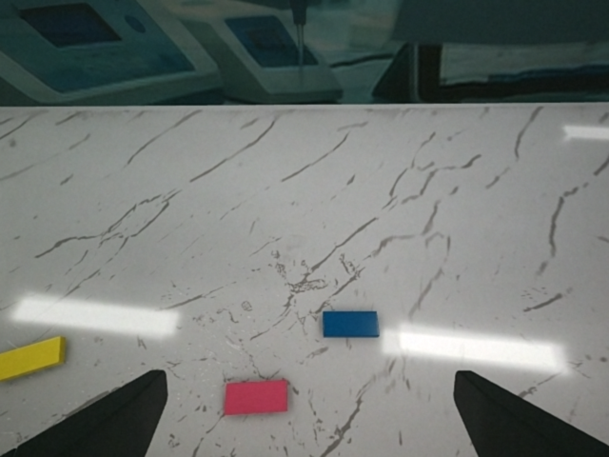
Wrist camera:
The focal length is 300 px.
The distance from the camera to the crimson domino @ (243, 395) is 21.2 cm.
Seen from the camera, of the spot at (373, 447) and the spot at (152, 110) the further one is the spot at (152, 110).
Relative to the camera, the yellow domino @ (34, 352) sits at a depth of 22.7 cm.
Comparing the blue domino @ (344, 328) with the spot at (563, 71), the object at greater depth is the spot at (563, 71).
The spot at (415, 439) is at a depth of 20.4 cm.
